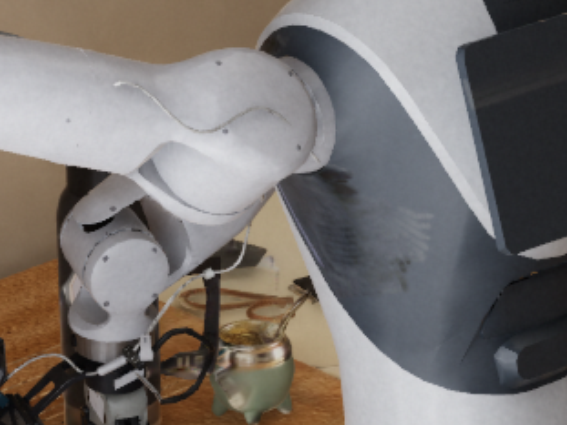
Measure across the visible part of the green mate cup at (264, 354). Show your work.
Real size ≈ 7.3 cm
Opposite edges: (219, 347), (293, 359)
Size in pixels = sqrt((293 - 219)^2 + (359 - 347)^2) = 75 px
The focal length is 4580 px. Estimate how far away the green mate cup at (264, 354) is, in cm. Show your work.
Depth = focal length * real size / size in pixels = 4580 * 7.3 / 75 = 445.8 cm
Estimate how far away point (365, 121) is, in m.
3.713
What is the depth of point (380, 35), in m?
3.696
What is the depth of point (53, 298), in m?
4.738
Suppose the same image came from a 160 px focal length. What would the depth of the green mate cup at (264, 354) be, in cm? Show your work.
Depth = focal length * real size / size in pixels = 160 * 7.3 / 75 = 15.6 cm
